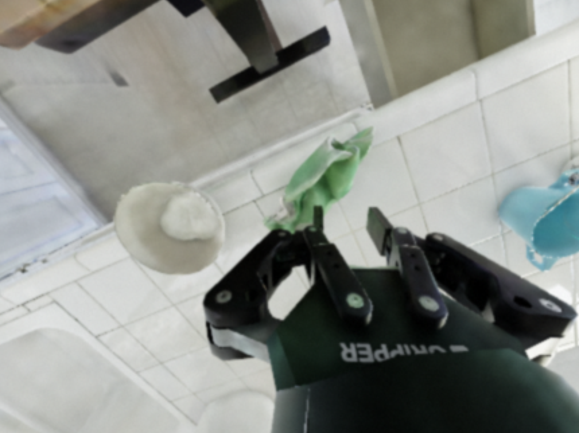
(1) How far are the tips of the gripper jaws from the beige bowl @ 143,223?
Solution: 26.8 cm
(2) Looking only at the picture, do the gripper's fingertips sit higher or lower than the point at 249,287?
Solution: higher
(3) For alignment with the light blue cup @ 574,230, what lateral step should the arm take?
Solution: right by 33.9 cm
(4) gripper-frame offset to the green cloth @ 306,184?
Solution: left by 3.2 cm / up by 2.5 cm / forward by 1.0 cm
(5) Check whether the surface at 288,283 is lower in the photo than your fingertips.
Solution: yes
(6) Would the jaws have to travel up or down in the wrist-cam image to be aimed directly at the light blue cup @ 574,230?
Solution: down
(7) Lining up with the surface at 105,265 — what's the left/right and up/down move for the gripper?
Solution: left by 35.7 cm / down by 14.3 cm
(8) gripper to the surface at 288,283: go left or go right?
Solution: left
